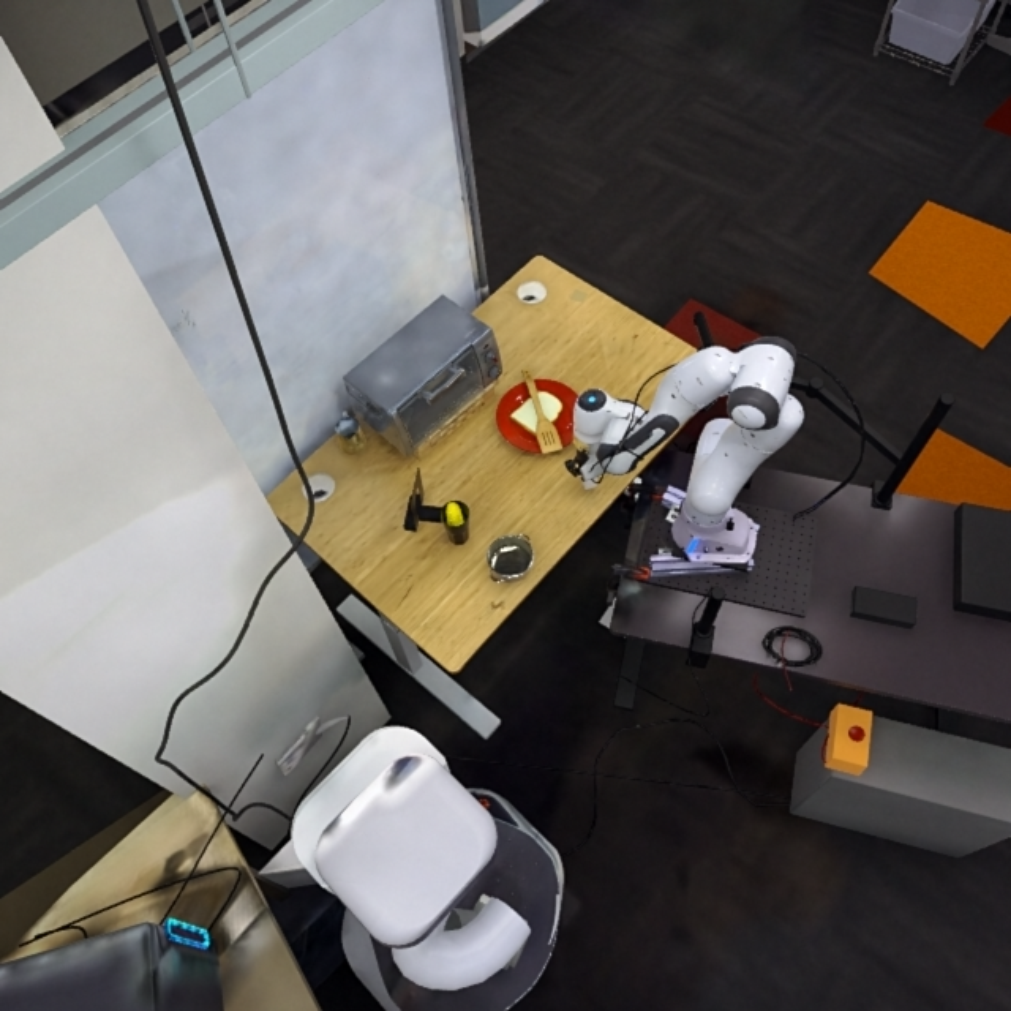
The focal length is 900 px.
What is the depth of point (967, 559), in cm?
239.5
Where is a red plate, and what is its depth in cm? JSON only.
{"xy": [515, 397], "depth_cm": 265.0}
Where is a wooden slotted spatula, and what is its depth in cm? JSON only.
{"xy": [542, 433], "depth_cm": 257.3}
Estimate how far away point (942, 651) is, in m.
2.335
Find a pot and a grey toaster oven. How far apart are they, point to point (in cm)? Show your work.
Pot: at (499, 556), depth ≈ 241.2 cm
Grey toaster oven: at (433, 364), depth ≈ 243.2 cm
Difference in the image plane ≈ 54.7 cm
Depth difference = 243.2 - 241.2 = 2.0 cm
Straight-line distance = √(difference in the image plane² + depth difference²) = √(54.7² + 2.0²) = 54.7 cm
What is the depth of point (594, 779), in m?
2.911
